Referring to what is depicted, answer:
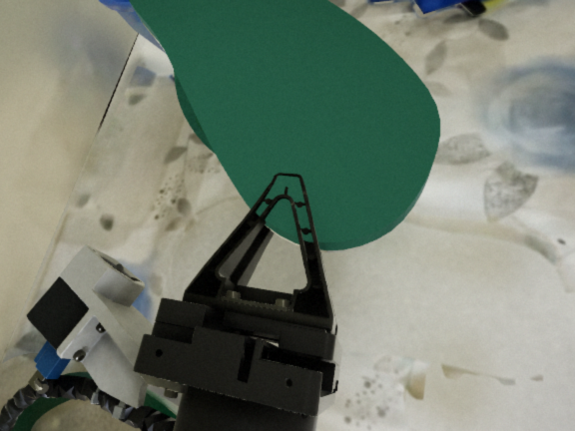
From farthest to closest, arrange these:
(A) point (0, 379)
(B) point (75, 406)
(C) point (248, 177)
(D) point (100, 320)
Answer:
(A) point (0, 379) → (B) point (75, 406) → (C) point (248, 177) → (D) point (100, 320)

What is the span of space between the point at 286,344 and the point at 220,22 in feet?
0.644

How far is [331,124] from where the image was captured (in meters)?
0.206

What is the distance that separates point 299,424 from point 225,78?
179 millimetres

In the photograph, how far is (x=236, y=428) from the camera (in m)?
0.141

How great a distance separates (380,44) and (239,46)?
80mm

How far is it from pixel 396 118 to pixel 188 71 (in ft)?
0.403

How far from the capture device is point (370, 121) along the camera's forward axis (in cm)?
20.3

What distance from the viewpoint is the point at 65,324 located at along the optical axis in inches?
7.11

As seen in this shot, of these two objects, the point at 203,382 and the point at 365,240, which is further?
the point at 365,240

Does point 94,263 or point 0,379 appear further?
point 0,379

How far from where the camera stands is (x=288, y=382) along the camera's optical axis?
132mm

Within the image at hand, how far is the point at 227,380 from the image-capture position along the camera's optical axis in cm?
12.7

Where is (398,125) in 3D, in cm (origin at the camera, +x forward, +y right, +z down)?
(19.9, 5.3, -4.3)

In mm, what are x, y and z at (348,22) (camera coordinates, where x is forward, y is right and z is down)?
(229, 34, -107)

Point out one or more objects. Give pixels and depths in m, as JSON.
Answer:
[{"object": "flip flop", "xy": [284, 98], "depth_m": 0.217}]

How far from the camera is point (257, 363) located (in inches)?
5.02

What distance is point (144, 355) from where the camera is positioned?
13.4cm
